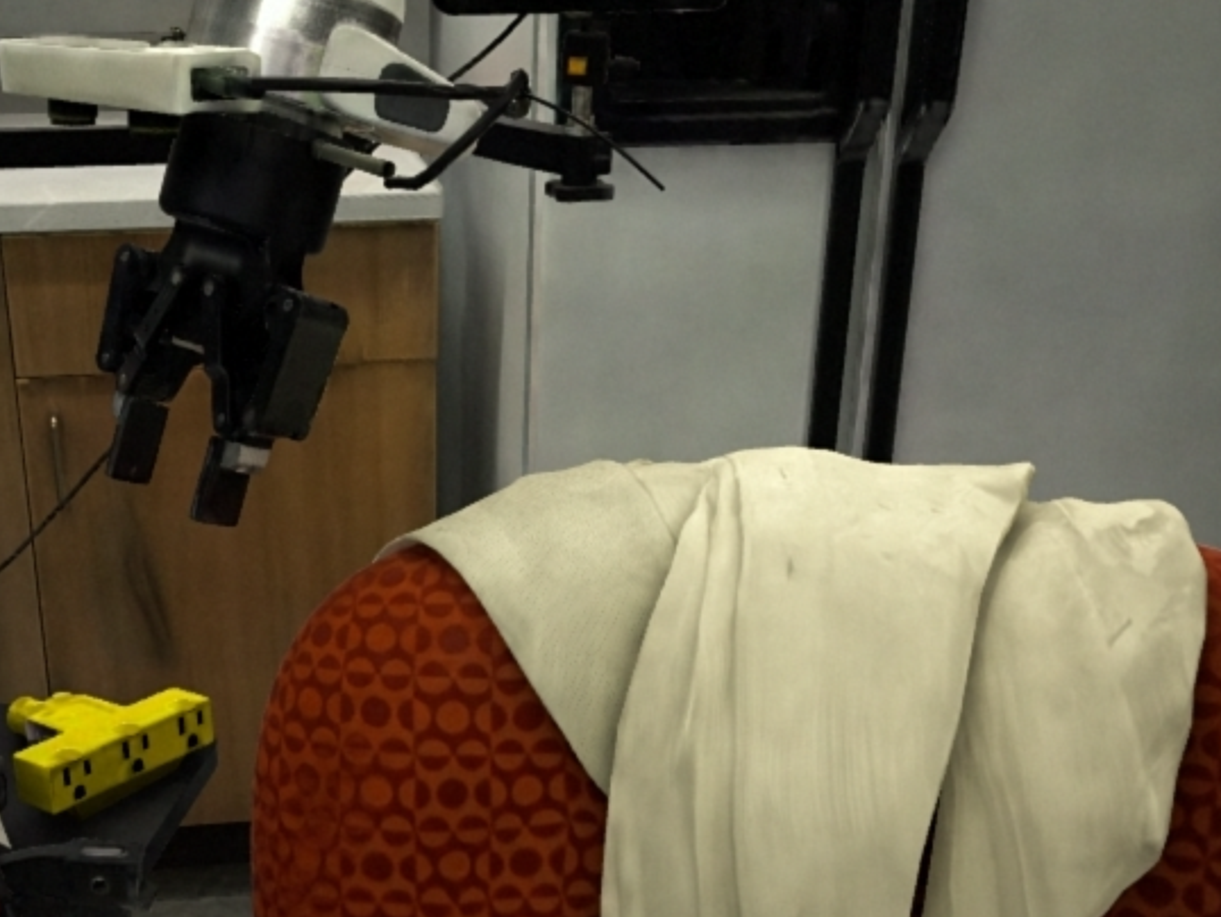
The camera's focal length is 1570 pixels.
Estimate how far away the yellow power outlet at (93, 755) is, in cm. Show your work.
Real size ≈ 9.9 cm
Endpoints: (13, 760), (194, 749)
Size in the image = √((194 - 13)² + (760 - 749)²) = 181 px
Distance = focal length · real size / size in the image = 1570 · 9.9 / 181 = 85.9 cm
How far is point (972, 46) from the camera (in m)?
1.454
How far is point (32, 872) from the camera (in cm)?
70.3
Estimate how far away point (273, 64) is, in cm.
62.6
